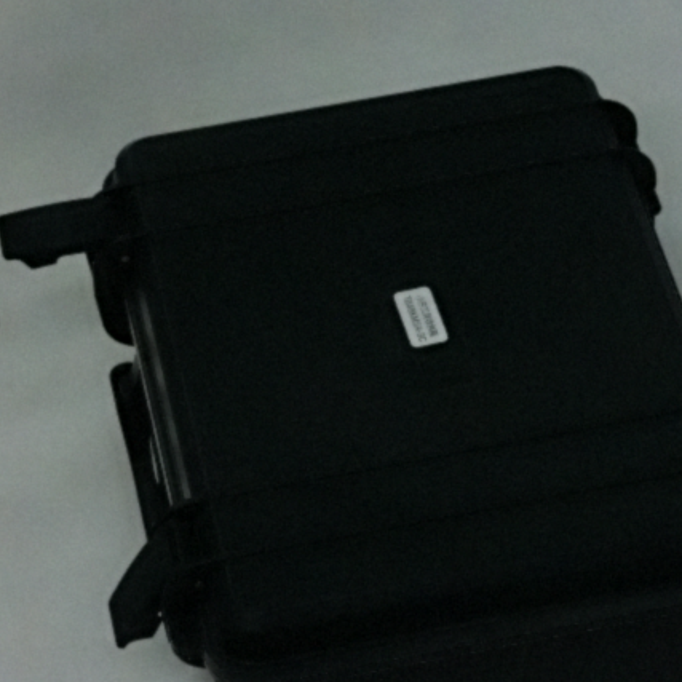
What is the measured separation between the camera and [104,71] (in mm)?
1515

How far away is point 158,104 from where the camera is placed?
4.913 ft

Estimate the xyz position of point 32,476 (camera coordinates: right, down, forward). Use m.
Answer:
(-0.133, 0.059, 1.344)

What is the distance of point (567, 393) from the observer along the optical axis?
3.917 ft

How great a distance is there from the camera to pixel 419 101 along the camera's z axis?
1306mm

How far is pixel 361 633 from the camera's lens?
1.141 metres

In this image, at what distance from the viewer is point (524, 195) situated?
1.266 metres

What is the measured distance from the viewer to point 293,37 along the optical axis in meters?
1.525

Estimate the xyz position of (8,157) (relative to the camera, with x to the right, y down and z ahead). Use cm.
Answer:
(-15.7, -8.7, 147.7)

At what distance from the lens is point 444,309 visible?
4.027ft
